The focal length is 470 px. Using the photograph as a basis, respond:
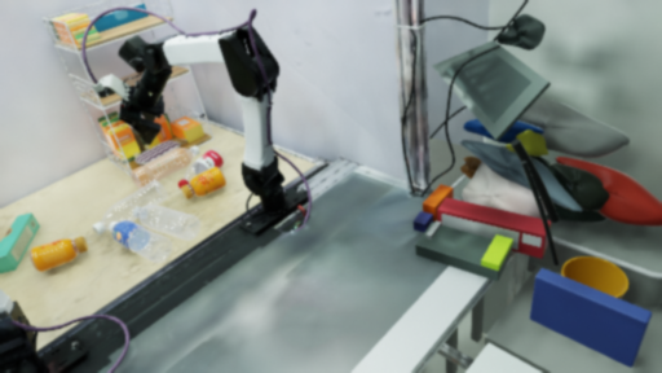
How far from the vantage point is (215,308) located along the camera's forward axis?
957 millimetres

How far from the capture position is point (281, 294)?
963 mm

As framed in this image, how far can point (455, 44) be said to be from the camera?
50.73 inches

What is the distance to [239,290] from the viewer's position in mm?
990

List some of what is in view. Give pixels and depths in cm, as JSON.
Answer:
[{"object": "teal long box", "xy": [14, 236], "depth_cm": 121.4}, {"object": "dark grey rectangular slab", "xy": [441, 248], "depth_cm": 96.3}, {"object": "white wire shelf", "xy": [102, 101], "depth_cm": 137.5}, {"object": "clear plastic bottle", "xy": [136, 200], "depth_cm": 126.3}]

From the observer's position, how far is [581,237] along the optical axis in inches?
39.88

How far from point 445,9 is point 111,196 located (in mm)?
1108

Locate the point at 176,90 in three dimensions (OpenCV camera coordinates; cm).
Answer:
(-58.1, -36.2, 175.1)

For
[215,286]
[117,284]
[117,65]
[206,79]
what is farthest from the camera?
[206,79]

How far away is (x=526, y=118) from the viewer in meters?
1.037

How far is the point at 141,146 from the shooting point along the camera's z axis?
5.233ft

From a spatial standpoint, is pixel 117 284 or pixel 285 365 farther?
pixel 117 284

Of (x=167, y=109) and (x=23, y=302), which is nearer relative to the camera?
(x=23, y=302)

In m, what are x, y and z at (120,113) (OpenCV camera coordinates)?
(-0.499, -0.174, 1.107)

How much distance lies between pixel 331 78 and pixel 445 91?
0.364m

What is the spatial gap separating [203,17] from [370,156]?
0.743 m

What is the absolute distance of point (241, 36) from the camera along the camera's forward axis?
3.188ft

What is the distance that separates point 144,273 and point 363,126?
2.188ft
